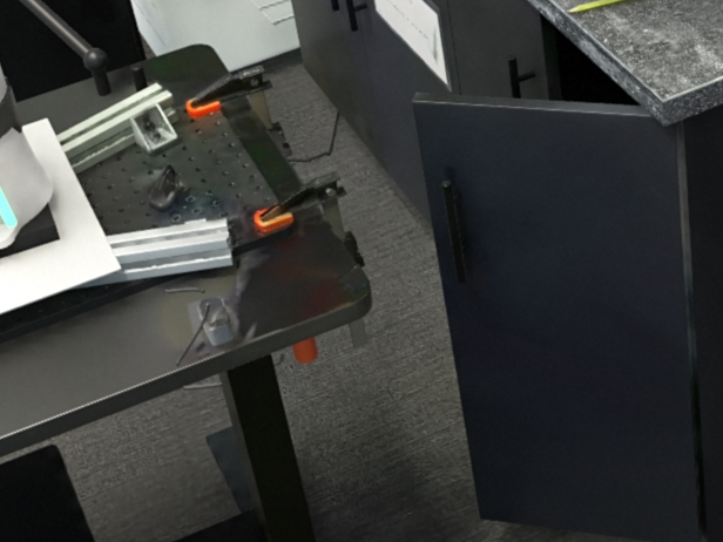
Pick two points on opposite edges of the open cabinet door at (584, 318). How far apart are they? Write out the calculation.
Physical size: about 31.6 cm
Edges: (448, 326), (688, 312)
Apparent size = sqrt((688 - 448)^2 + (326 - 312)^2) = 240 px
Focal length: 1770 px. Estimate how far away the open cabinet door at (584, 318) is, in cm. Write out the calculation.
Distance from the camera = focal length * physical size / apparent size = 1770 * 31.6 / 240 = 233.1 cm
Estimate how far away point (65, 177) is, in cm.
203.2
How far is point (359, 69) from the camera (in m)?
3.101
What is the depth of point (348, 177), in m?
3.338
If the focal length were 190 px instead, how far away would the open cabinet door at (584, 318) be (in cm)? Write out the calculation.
Distance from the camera = focal length * physical size / apparent size = 190 * 31.6 / 240 = 25.0 cm
